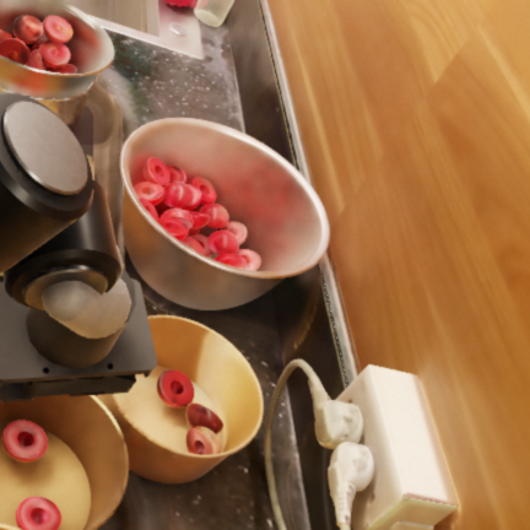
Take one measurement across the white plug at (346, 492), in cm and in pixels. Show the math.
Physical size ≈ 5.8 cm
Opposite edges: (340, 524), (356, 444)
Apparent size = √((356 - 340)² + (524 - 444)²) = 82 px
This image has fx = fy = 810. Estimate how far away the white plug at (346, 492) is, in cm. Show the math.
Depth = focal length × physical size / apparent size = 810 × 5.8 / 82 = 57.3 cm
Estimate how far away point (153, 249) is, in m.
0.743
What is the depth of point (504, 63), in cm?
61.8
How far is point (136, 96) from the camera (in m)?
1.053
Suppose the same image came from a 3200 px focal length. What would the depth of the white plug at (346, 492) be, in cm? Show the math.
Depth = focal length × physical size / apparent size = 3200 × 5.8 / 82 = 226.3 cm
